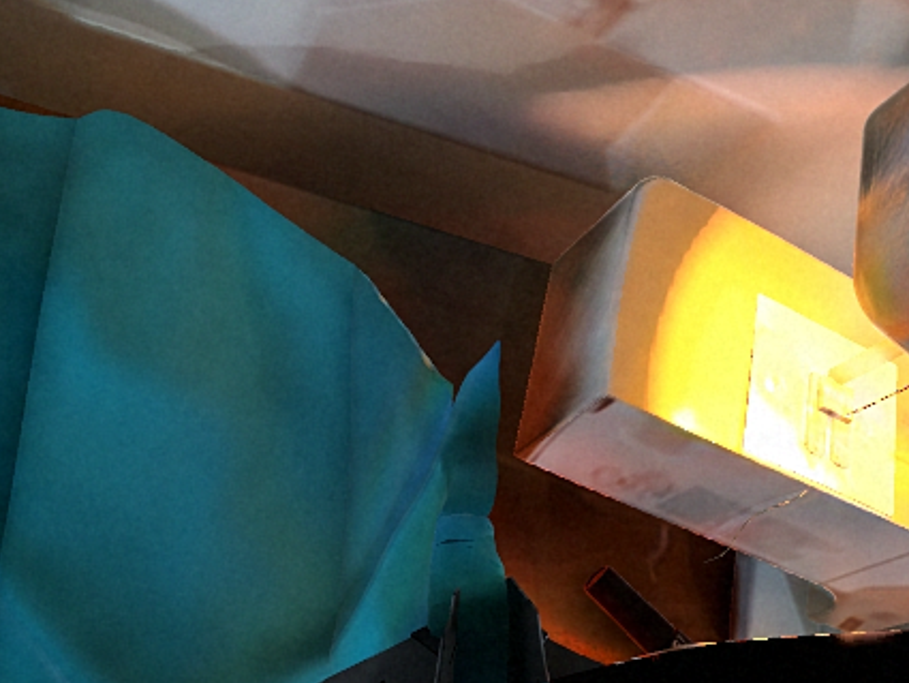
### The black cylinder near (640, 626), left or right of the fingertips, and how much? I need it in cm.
right 7.3

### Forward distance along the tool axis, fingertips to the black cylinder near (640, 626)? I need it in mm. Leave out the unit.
202

